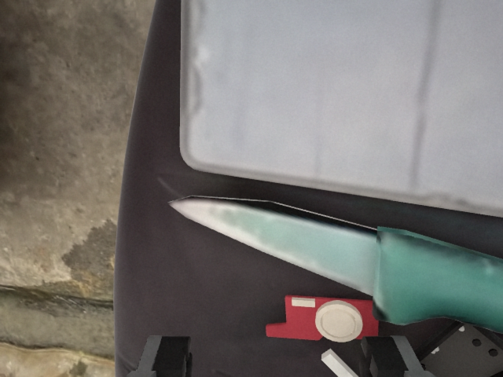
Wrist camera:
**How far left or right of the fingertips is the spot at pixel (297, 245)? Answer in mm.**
7 mm to the right

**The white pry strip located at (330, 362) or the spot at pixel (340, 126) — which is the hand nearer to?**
the white pry strip located at (330, 362)

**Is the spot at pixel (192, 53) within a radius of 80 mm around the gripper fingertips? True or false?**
false

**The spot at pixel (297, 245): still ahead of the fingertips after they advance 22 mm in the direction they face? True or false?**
false

